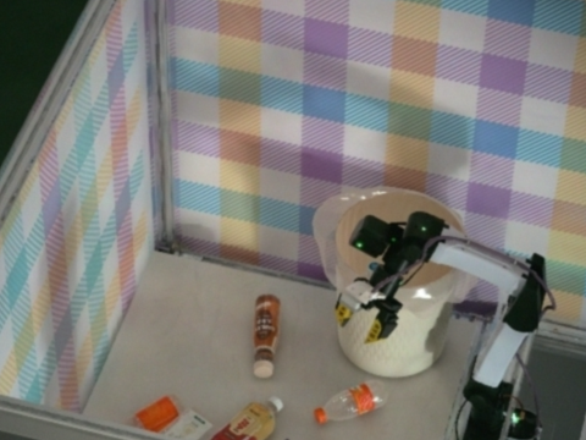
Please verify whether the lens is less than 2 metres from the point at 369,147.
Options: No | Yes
No
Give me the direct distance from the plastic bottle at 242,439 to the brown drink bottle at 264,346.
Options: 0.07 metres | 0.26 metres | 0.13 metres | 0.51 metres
0.26 metres
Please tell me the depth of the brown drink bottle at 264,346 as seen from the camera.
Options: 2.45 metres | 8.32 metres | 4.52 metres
4.52 metres
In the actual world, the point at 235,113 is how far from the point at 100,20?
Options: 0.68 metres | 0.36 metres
0.68 metres
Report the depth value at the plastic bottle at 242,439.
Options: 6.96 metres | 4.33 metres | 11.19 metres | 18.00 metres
4.33 metres
